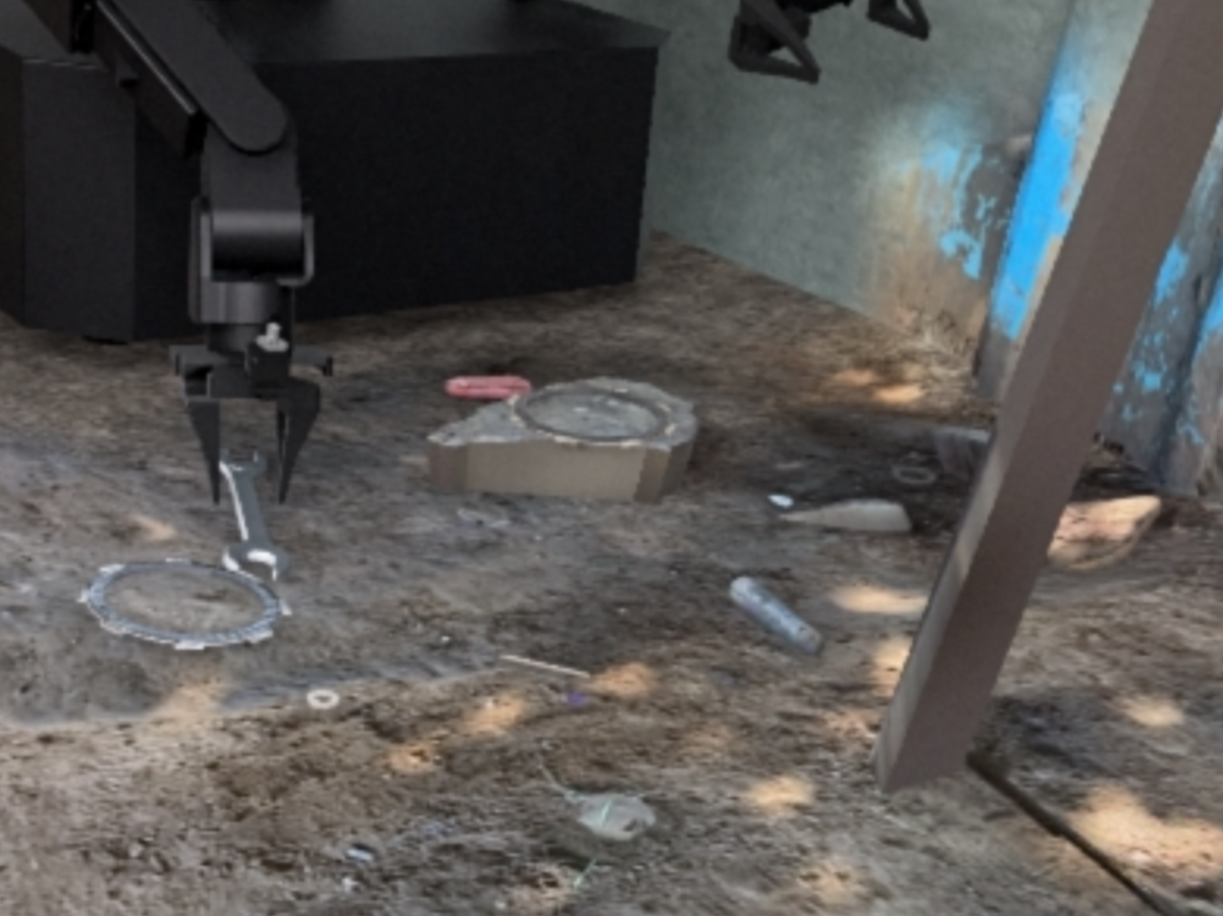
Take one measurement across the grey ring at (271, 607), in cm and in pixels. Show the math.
Physical size ≈ 11.9 cm
Edges: (88, 603), (288, 603)
Apparent size = 288 - 88 = 200 px
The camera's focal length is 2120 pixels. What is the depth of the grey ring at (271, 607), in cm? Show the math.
Depth = focal length · physical size / apparent size = 2120 · 11.9 / 200 = 126.1 cm
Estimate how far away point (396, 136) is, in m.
1.691
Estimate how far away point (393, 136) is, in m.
1.689
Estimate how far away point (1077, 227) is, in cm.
99.6
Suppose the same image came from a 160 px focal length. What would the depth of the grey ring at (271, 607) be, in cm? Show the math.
Depth = focal length · physical size / apparent size = 160 · 11.9 / 200 = 9.5 cm
